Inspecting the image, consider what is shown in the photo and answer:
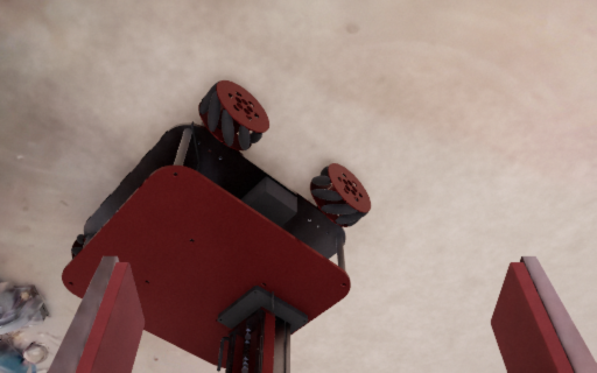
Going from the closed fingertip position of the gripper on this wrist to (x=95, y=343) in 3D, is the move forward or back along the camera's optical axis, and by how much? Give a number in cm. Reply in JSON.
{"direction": "back", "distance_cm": 2.6}

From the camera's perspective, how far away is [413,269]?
1864 mm

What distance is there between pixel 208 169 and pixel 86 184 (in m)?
0.463

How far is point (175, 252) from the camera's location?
134.4cm

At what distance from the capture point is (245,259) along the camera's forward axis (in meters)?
1.359

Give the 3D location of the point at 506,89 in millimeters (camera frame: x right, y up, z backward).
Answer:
(553, 259, -1451)

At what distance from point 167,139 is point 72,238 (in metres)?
0.647

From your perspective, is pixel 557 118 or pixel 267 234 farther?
pixel 557 118

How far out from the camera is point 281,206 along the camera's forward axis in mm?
1408

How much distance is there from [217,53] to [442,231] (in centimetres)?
90.6

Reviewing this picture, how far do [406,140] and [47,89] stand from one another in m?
0.986

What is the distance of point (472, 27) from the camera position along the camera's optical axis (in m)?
1.348

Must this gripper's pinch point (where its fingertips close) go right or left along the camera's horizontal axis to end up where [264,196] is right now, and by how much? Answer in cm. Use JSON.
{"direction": "left", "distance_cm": 9.2}

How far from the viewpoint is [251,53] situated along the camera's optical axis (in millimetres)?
1387

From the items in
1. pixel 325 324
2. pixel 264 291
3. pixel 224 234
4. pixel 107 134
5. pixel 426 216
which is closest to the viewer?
pixel 224 234

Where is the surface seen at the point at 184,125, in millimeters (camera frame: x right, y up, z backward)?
(-278, 149, -1333)

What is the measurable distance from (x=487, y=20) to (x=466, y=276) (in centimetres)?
91.2

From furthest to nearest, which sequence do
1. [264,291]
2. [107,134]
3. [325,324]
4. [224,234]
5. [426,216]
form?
[325,324] → [426,216] → [107,134] → [264,291] → [224,234]

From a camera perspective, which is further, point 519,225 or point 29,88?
point 519,225

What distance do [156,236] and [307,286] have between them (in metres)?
0.404

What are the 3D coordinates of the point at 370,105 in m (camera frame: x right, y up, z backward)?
(0.194, 0.220, -1.480)

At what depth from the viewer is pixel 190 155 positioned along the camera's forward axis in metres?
1.387

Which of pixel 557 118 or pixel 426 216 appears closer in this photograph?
pixel 557 118

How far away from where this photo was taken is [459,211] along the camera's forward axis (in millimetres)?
1708

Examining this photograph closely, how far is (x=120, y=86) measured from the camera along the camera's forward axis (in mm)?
1444

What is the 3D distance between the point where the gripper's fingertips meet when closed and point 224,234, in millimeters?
1188

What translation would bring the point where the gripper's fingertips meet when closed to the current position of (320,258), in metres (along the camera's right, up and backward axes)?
(0.049, -0.151, -1.218)
